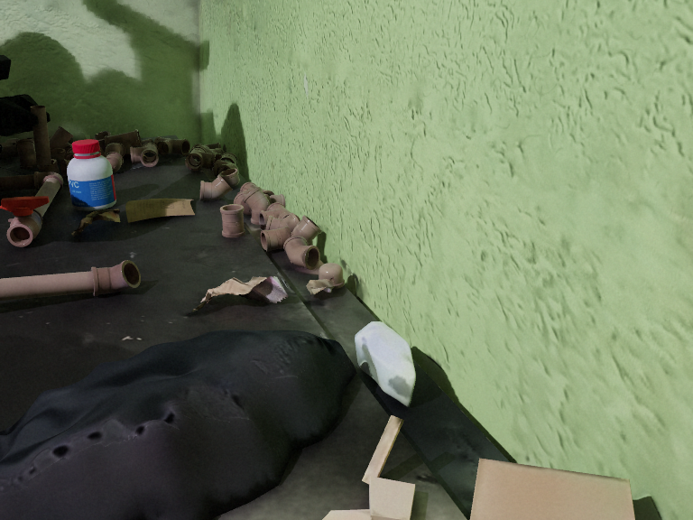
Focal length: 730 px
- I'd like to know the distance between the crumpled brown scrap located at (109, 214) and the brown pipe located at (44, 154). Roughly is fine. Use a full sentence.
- The straight-line distance between the crumpled brown scrap located at (109, 214) and the brown pipe located at (44, 154) is 34 centimetres.
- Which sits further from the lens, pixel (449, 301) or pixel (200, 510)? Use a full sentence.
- In terms of distance to the camera, between pixel (200, 510) and pixel (449, 301) the larger belongs to pixel (449, 301).
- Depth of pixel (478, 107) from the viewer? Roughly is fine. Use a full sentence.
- From the lens, pixel (478, 107) is about 67 centimetres away.
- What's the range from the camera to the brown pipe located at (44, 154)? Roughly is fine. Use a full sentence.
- The camera is separated from the brown pipe located at (44, 154) by 138 centimetres.
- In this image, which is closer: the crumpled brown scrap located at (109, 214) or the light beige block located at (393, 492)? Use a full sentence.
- From the camera's viewpoint, the closer of the crumpled brown scrap located at (109, 214) and the light beige block located at (393, 492) is the light beige block.
